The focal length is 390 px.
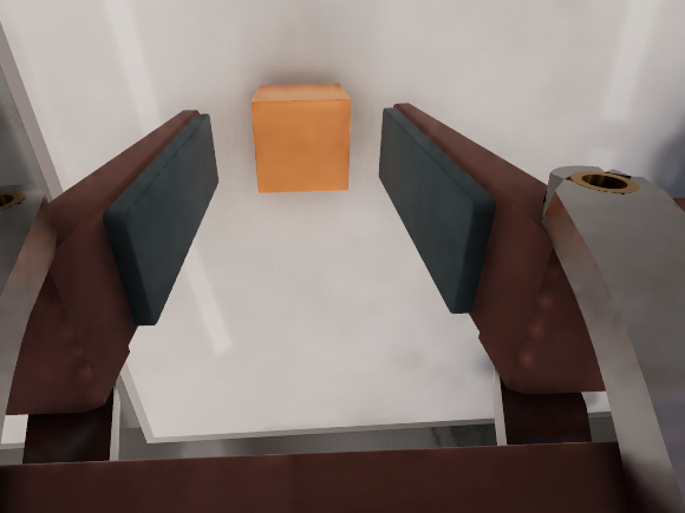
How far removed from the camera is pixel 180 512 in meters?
0.02

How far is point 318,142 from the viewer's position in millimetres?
110

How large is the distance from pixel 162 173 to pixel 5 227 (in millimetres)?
31

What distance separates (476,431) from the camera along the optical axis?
0.24 meters

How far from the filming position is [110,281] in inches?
1.96

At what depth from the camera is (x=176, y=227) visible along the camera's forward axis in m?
0.07

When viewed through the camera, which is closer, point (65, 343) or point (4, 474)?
point (4, 474)

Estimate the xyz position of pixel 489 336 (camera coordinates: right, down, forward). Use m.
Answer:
(0.020, 0.011, 0.058)

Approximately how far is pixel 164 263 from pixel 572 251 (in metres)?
0.06

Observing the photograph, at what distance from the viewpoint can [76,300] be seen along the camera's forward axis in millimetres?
42

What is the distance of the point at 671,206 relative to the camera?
1.52 inches

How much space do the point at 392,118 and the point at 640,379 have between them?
8.1 cm

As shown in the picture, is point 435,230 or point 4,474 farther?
point 435,230

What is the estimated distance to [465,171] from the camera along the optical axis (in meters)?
0.06

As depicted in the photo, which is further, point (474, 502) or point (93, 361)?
point (93, 361)

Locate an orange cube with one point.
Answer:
[298,123]

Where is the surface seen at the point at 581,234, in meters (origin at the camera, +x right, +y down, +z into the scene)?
(0.019, -0.002, 0.034)
